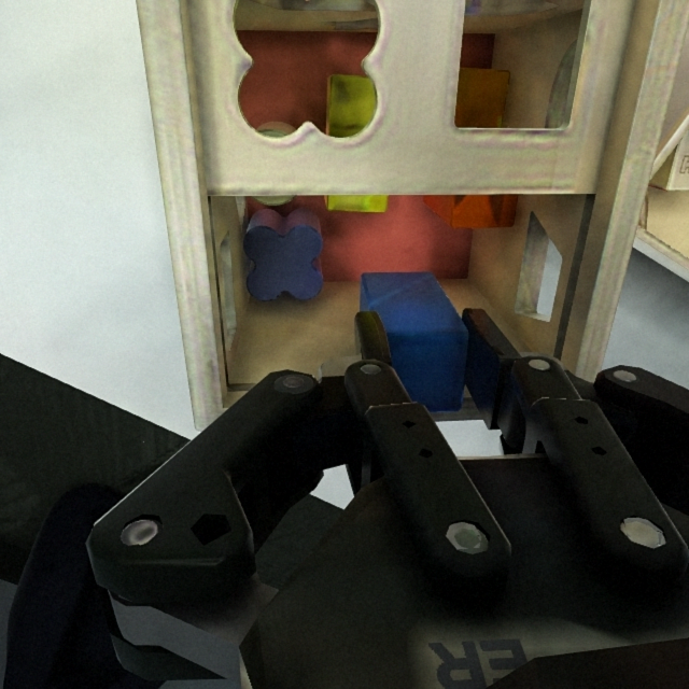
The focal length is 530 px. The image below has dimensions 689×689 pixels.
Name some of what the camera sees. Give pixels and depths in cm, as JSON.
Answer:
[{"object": "blue clover block", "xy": [277, 265], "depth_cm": 24.3}]

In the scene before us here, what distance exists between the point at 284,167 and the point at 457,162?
0.051 m

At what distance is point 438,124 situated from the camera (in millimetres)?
153

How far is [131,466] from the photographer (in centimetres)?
124.2

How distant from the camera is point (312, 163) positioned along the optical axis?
0.506ft

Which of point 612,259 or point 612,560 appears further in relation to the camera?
point 612,259

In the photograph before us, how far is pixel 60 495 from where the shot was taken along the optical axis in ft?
4.142

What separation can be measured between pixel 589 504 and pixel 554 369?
50 millimetres

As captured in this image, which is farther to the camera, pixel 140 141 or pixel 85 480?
pixel 85 480

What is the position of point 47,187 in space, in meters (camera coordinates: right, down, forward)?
(-0.154, -0.081, 0.274)

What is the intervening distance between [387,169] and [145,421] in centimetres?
115.5

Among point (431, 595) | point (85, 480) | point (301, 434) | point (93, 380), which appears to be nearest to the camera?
point (431, 595)

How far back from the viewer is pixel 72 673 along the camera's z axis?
109.5 cm

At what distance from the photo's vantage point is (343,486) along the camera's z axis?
0.375 metres

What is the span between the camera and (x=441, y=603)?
0.069 metres

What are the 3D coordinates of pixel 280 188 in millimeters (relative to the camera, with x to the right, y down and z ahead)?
(-19, -46, 157)

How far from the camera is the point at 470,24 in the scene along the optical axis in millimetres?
211
